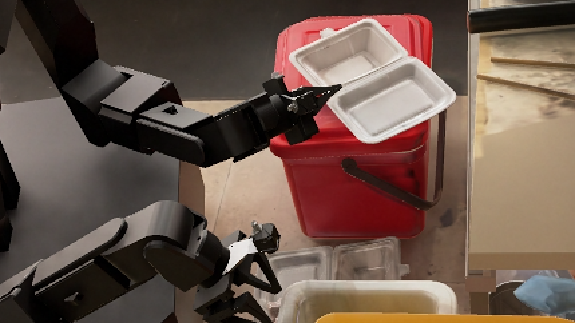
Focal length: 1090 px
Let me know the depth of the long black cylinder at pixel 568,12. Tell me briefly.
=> It's roughly 1.31 m from the lens.
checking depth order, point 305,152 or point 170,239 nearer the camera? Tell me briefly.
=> point 170,239
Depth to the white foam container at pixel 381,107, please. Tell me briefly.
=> Maybe 1.70 m.
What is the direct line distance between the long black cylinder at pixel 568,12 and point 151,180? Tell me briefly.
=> Around 0.76 m.
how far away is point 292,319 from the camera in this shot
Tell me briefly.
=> 1.52 m or so.
